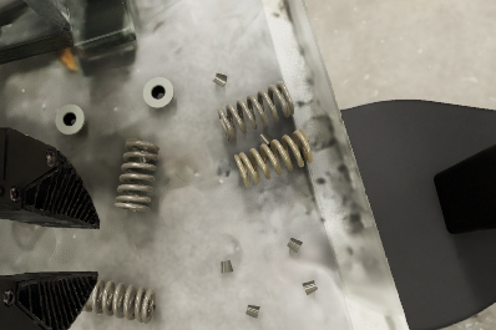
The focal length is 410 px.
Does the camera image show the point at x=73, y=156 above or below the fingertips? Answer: Above
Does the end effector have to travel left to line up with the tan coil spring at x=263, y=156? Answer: No
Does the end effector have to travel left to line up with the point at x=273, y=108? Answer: No
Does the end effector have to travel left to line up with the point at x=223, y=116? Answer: No
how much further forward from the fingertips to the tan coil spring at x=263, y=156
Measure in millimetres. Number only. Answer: 119
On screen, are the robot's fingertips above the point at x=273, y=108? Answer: No
